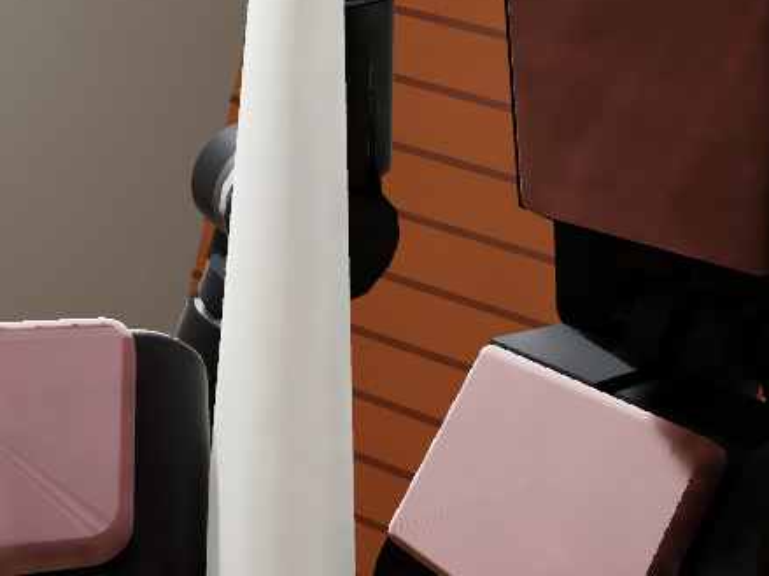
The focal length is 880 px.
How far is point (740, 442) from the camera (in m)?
0.064
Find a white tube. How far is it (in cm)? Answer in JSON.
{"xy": [284, 401], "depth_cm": 8.1}
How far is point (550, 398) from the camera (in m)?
0.071
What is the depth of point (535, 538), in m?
0.066
